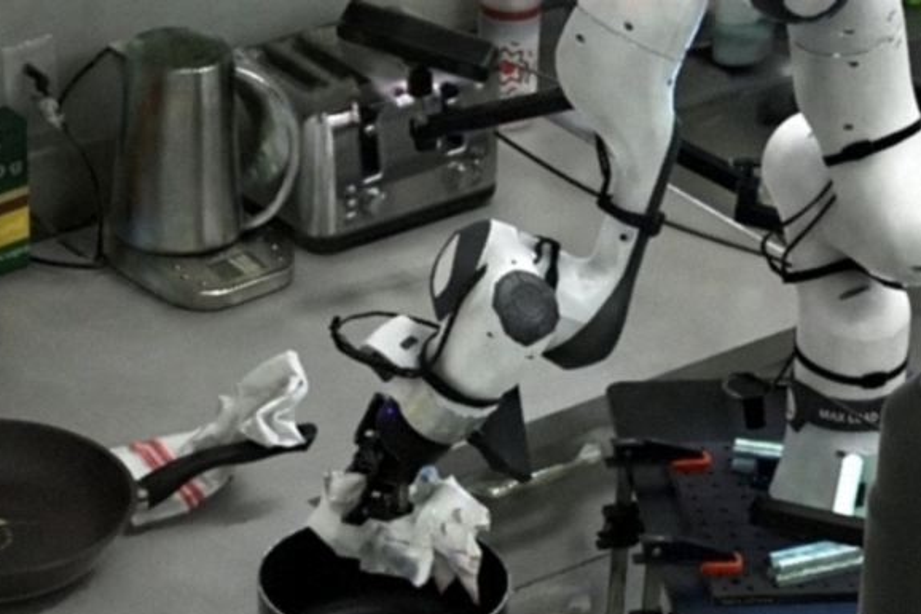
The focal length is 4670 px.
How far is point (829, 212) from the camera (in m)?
4.48
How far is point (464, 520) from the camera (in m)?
4.51
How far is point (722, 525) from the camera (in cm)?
469.3
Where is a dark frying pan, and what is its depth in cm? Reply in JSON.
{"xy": [40, 479], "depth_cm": 482.2}
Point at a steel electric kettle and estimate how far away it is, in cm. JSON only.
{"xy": [160, 94], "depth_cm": 513.0}
